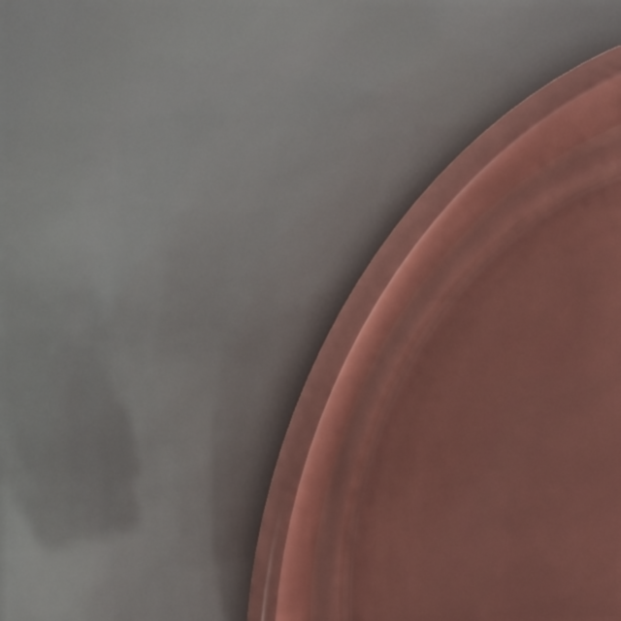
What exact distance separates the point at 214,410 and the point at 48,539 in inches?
1.32

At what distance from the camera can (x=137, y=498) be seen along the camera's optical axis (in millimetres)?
105

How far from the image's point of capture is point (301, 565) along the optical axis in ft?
0.317

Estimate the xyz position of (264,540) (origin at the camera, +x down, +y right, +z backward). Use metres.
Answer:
(0.030, -0.006, -0.083)

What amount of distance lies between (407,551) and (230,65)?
90 mm

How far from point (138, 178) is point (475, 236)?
0.058 m

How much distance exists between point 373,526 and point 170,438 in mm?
38

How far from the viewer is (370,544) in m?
0.108

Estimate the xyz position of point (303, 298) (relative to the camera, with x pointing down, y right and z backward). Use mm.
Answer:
(-2, -1, -110)

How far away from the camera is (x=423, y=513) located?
0.365 feet

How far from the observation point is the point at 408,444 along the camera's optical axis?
0.110m

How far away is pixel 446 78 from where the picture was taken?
116mm

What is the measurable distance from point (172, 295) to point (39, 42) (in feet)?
0.149

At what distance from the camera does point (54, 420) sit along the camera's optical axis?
0.333 feet

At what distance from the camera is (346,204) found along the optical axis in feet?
0.367

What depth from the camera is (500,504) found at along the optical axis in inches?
4.51

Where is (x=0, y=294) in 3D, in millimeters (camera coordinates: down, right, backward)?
(-3, -49, -99)
